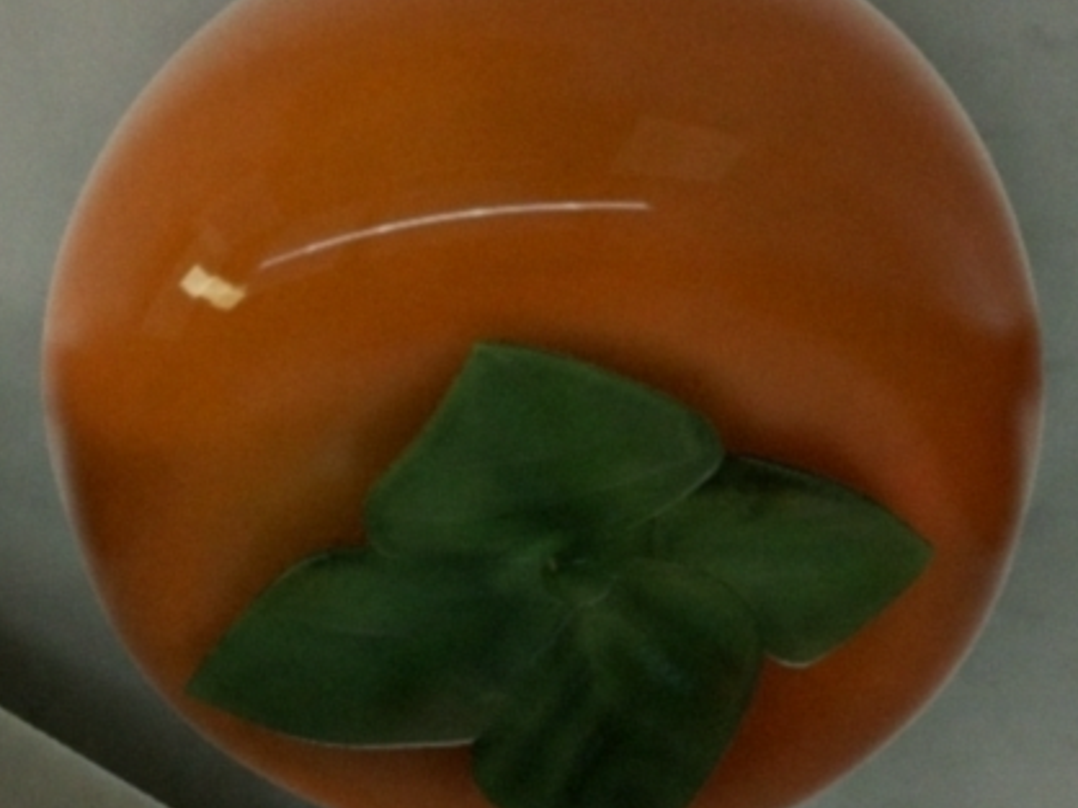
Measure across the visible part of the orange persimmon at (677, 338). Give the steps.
Real size ≈ 6.9 cm
Edge pixels: (75, 540), (1018, 225)
Size in pixels = √((1018 - 75)² + (540 - 225)²) = 994 px
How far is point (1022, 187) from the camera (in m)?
0.129
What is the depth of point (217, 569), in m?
0.083
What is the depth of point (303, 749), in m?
0.096
